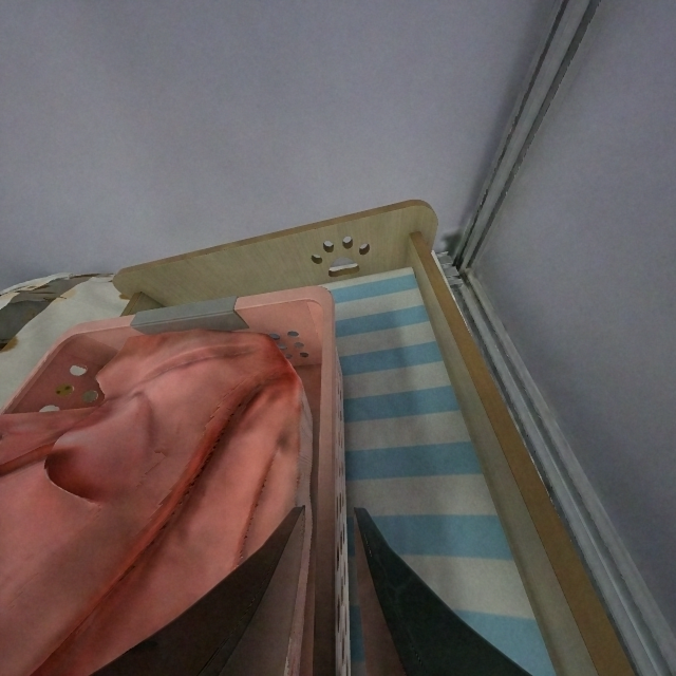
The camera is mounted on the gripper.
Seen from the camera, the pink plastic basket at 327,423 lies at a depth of 80 millimeters.
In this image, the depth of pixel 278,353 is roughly 127 millimeters.
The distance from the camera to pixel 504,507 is 114 millimeters.
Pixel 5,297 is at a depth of 264 millimeters.
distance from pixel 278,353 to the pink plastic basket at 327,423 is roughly 64 millimeters
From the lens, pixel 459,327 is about 144 millimeters away.
